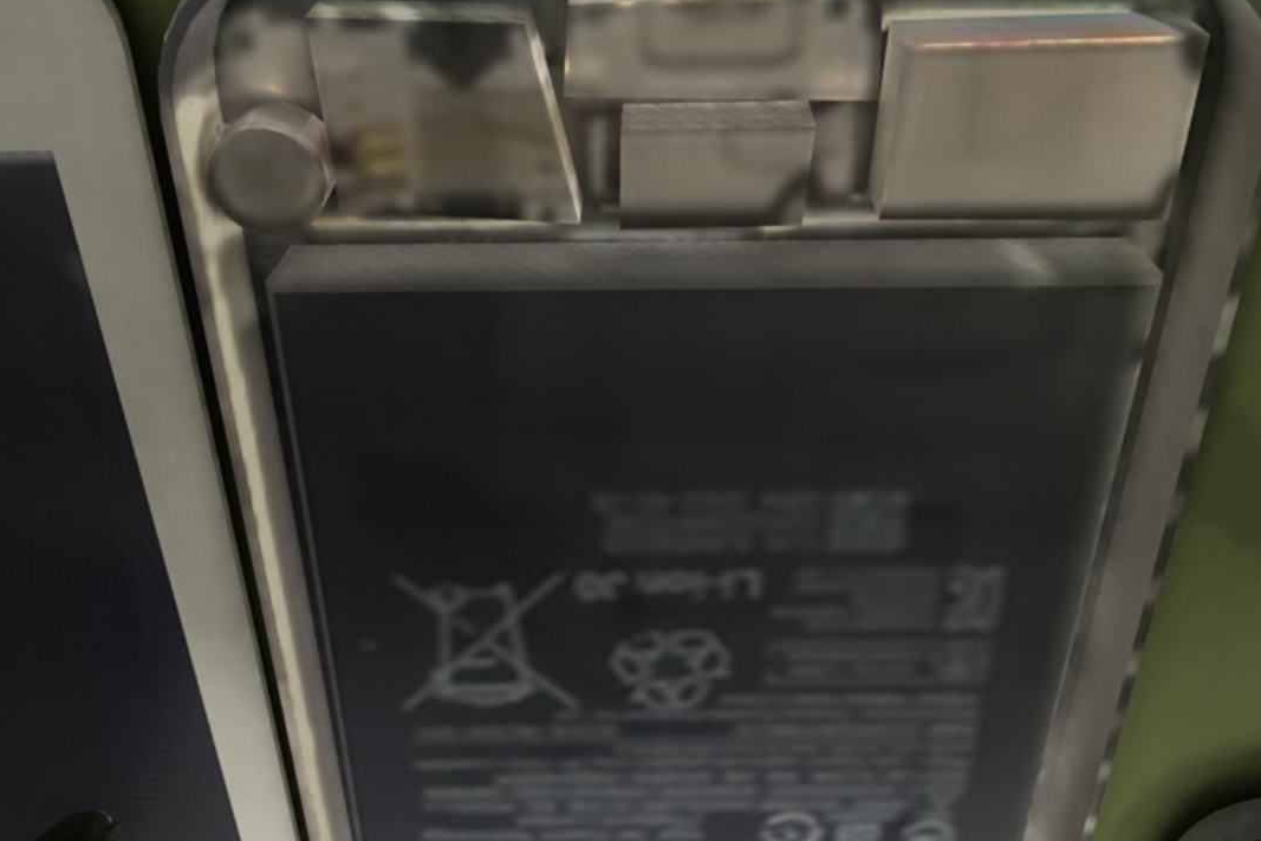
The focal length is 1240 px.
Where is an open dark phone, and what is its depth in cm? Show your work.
Position in the image: (793, 209)
Opposite edges: (218, 396), (1212, 396)
Size in pixels = 1212 - 218 = 994 px
True size ~ 7.4 cm
Distance from the camera = focal length * true size / size in pixels = 1240 * 7.4 / 994 = 9.2 cm
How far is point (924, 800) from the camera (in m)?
0.109
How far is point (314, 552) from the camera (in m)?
0.096
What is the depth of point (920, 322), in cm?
8.5
